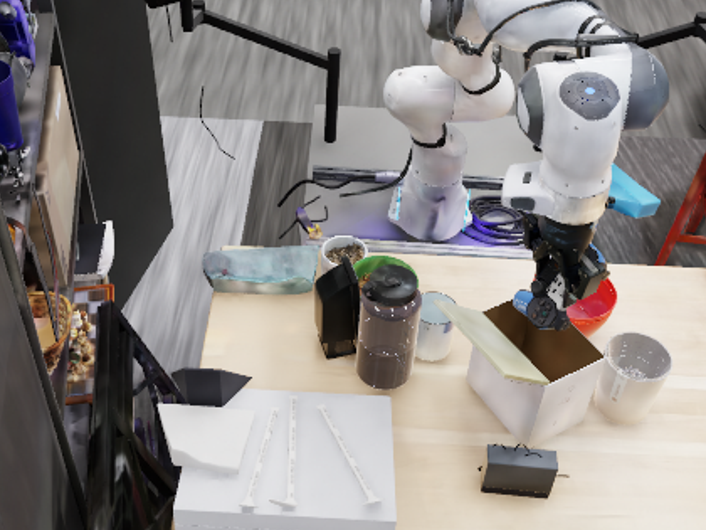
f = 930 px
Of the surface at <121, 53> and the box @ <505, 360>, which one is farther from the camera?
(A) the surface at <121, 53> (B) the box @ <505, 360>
(A) the surface at <121, 53>
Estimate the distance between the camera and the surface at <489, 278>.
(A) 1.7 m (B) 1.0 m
(A) 1.7 m
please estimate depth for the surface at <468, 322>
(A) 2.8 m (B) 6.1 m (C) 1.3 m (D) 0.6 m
(C) 1.3 m
